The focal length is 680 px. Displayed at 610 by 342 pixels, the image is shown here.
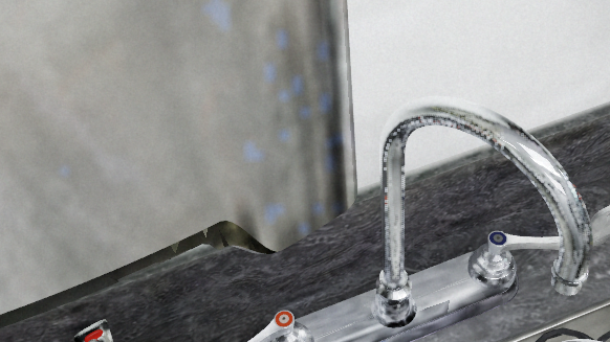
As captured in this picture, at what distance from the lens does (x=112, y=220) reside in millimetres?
238

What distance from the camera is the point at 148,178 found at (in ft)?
0.766

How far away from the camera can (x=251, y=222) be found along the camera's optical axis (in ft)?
0.907

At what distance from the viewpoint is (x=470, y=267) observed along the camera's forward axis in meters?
0.641

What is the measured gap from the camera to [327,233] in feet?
2.040

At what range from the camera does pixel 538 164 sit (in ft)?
1.221

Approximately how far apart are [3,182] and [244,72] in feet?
0.270

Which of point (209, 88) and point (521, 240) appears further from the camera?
point (521, 240)

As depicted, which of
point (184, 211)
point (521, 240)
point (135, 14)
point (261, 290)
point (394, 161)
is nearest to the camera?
point (135, 14)

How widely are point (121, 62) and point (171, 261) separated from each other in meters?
0.403

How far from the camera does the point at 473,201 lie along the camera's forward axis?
668mm

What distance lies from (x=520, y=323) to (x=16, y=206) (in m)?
0.513

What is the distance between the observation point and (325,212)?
0.992ft

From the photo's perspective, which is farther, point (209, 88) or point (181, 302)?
point (181, 302)

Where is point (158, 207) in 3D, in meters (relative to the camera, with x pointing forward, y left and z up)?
(0.245, 0.052, -0.013)

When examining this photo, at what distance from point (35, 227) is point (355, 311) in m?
0.443

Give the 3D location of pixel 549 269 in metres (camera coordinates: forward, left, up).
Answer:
(0.658, -0.234, -0.094)
